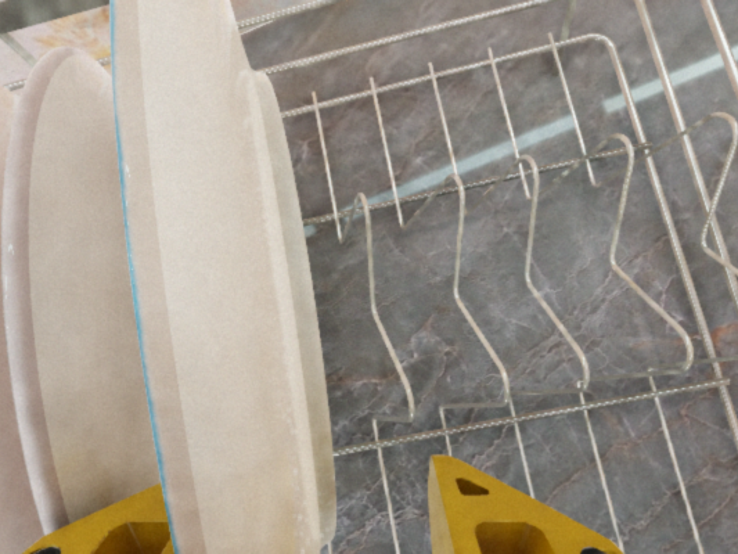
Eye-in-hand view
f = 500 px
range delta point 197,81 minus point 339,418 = -19 cm
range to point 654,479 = 23 cm
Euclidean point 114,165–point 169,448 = 9 cm
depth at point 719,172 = 25 cm
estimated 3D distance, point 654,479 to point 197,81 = 25 cm
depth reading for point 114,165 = 12 cm
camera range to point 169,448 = 5 cm
